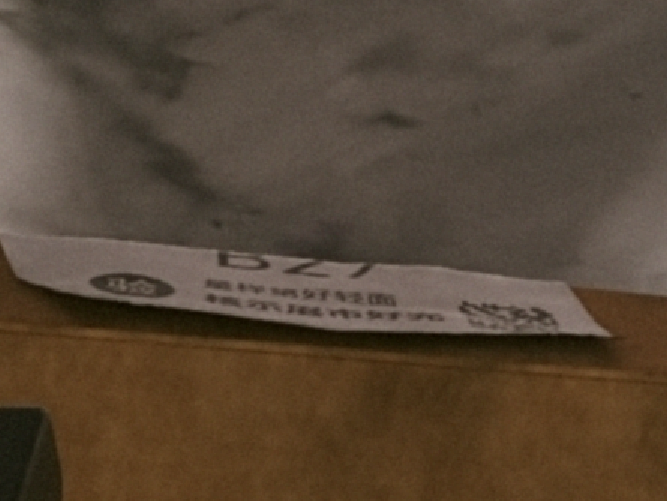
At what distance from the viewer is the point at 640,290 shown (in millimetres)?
312

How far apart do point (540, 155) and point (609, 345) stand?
0.272 ft

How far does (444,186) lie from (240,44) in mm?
47

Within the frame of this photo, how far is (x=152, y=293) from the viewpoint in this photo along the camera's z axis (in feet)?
0.656

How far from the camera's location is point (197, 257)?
216mm

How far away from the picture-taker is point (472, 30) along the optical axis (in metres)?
0.259

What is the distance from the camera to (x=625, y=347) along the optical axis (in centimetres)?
20.5

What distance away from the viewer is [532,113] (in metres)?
0.274

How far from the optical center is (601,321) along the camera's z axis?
0.213 m

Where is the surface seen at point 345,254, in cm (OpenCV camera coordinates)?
(0.2, 0.1, 32.1)

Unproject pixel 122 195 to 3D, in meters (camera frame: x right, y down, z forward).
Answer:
(-0.040, -0.010, 0.319)

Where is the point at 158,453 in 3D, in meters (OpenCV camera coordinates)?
(-0.020, 0.023, 0.195)

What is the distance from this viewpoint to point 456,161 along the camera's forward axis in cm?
28.9

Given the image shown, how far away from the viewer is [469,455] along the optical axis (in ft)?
0.651
